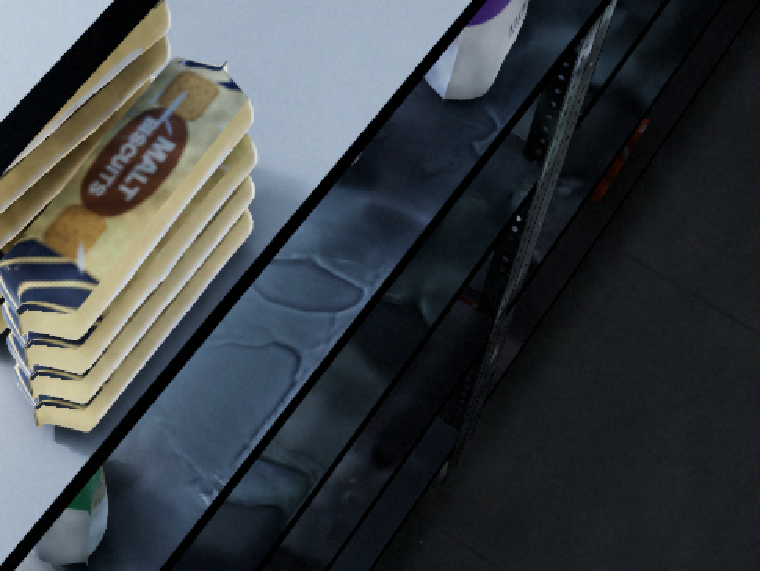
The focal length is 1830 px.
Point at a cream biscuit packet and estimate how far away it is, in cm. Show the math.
Pixel: (86, 245)
Opposite edges: (18, 325), (228, 74)
Apparent size = √((228 − 18)² + (325 − 74)²) = 327 px
Physical size ≈ 19.6 cm
Distance from the camera = focal length × physical size ÷ apparent size = 1830 × 19.6 ÷ 327 = 109.7 cm
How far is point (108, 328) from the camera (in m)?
1.053
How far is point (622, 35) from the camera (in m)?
2.241
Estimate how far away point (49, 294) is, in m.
1.005
